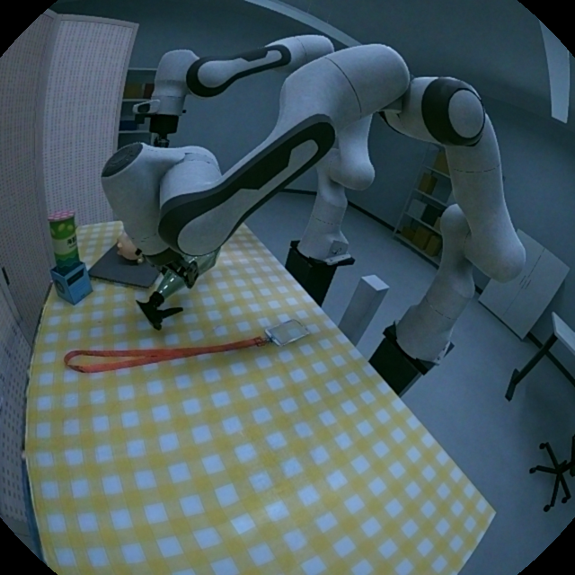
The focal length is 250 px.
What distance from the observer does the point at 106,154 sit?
104.4 centimetres

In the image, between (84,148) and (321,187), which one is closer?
(321,187)

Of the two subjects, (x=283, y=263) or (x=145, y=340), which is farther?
(x=283, y=263)

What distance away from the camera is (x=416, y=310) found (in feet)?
1.96

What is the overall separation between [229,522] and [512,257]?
64.6 centimetres

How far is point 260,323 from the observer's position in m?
0.59

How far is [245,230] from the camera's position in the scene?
100.3cm

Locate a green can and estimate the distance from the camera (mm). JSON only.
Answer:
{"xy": [65, 260], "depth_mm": 412}

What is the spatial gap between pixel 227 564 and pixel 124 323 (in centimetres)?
49.3

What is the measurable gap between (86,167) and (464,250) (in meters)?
1.68

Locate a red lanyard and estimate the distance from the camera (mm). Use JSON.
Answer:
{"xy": [287, 331], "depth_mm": 590}

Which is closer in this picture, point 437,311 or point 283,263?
point 437,311

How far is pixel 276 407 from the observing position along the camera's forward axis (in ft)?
1.38

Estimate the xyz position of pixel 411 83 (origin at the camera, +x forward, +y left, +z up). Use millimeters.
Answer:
(254, -182, 299)

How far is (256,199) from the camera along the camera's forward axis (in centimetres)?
28.9

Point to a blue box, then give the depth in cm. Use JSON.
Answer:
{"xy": [81, 284], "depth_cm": 47.0}

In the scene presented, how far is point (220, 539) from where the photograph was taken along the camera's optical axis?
8.33 inches

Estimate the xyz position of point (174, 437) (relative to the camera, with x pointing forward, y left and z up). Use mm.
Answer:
(323, 177, -236)

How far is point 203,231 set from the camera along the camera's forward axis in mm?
278

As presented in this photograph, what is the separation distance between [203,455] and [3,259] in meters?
1.14
